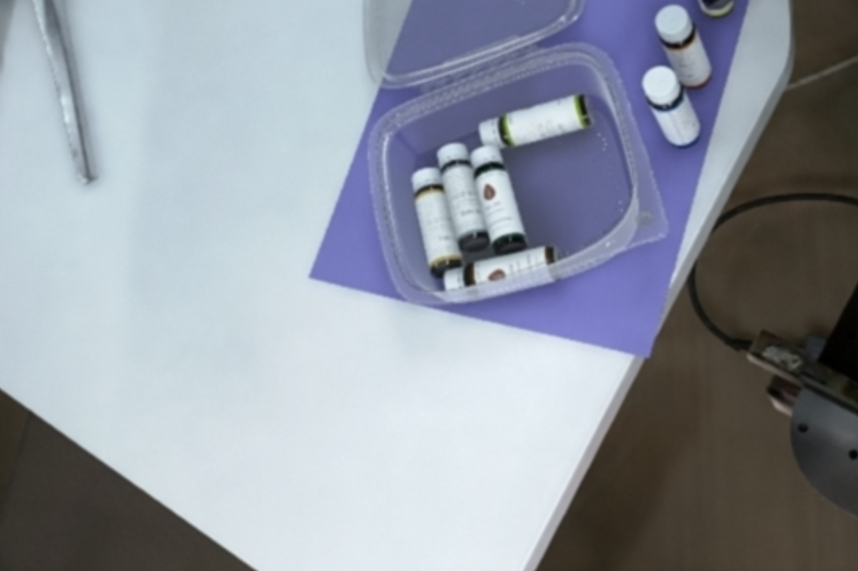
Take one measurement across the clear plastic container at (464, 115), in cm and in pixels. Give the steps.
Physical span ≈ 17.8 cm
Endpoints: (367, 147), (615, 68)
Span in the image = √((615 − 367)² + (147 − 68)²) = 260 px
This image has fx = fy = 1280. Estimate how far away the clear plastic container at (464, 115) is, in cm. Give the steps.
Distance from the camera = focal length × physical span / span in the image = 1280 × 17.8 / 260 = 87.6 cm
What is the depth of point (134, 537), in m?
1.207
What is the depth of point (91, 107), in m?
1.097
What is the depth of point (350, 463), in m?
0.857
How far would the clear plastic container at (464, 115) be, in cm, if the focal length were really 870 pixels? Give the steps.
Distance from the camera = focal length × physical span / span in the image = 870 × 17.8 / 260 = 59.6 cm
